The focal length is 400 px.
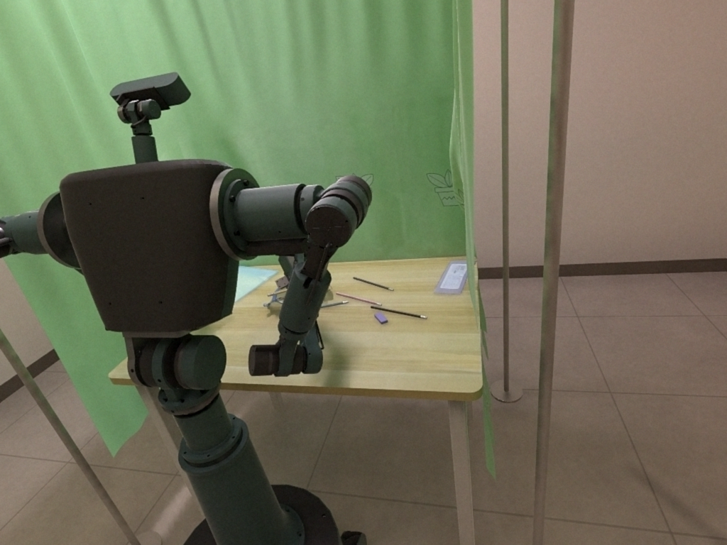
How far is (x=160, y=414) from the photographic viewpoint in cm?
122.1

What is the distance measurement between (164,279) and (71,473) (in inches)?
67.40

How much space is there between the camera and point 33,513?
5.397 ft

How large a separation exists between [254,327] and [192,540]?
2.052 ft

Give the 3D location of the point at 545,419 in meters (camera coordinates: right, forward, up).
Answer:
(0.335, 0.740, -0.270)

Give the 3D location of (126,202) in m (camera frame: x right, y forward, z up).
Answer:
(-0.410, 0.694, 0.121)

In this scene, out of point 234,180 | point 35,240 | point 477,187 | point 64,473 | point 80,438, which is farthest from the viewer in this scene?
point 477,187

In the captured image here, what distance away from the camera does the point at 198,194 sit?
2.241 feet

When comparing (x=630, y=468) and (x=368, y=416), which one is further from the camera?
(x=368, y=416)

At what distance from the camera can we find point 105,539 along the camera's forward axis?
149.1 cm

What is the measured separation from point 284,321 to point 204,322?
6.27 inches

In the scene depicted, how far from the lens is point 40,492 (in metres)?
1.737

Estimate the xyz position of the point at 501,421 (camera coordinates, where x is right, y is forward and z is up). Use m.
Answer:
(0.582, 1.693, -0.627)

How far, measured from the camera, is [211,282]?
0.730 metres

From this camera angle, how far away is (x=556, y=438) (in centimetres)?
157.8

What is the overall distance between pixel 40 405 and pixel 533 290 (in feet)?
8.128

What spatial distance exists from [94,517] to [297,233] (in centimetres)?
166.6

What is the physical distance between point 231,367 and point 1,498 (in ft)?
5.125

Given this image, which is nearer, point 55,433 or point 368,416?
point 368,416

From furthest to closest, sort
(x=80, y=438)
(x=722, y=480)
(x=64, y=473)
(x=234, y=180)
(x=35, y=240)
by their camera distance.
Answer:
(x=80, y=438) > (x=64, y=473) > (x=722, y=480) > (x=35, y=240) > (x=234, y=180)

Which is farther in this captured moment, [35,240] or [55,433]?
[55,433]

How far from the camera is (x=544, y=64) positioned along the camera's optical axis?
7.120 ft

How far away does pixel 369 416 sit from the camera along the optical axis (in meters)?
1.830
